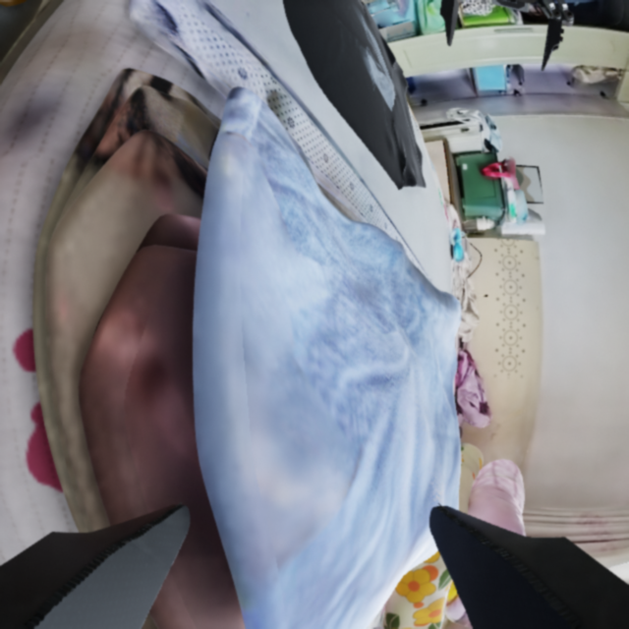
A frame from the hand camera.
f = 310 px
Relative to my fingertips, how far to the side is the folded beige cloth located at 146,173?
A) right: 0.06 m
B) left: 0.06 m
B
Along the direction of approach, how far does the light blue folded garment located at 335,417 lie ahead of the tips?
A) 0.04 m
B) 0.02 m
A
How far do I shift left or right to line up with the light blue folded garment?
right: 0.01 m
Which way is the surface at 275,123, left or right of the gripper jaws?
A) right
B) left
B
